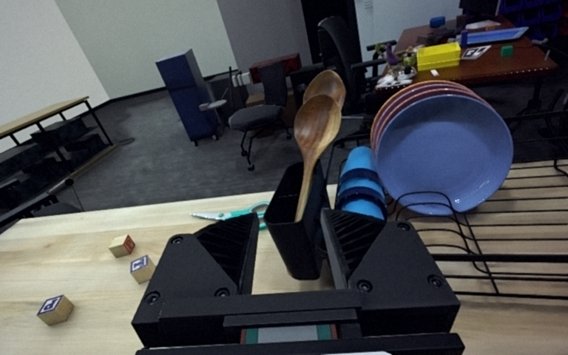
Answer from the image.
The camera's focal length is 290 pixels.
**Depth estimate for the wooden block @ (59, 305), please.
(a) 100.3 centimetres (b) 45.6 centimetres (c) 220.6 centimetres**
b

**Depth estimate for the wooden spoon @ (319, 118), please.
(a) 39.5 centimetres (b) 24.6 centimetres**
a

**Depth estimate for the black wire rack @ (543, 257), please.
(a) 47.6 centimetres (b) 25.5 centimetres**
b

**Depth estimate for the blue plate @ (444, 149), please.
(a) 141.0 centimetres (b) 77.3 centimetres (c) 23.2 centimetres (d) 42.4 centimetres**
d

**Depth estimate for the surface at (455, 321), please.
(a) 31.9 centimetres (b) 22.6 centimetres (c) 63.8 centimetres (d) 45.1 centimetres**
a

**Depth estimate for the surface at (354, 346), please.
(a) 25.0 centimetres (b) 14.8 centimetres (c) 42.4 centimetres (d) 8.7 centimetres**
d

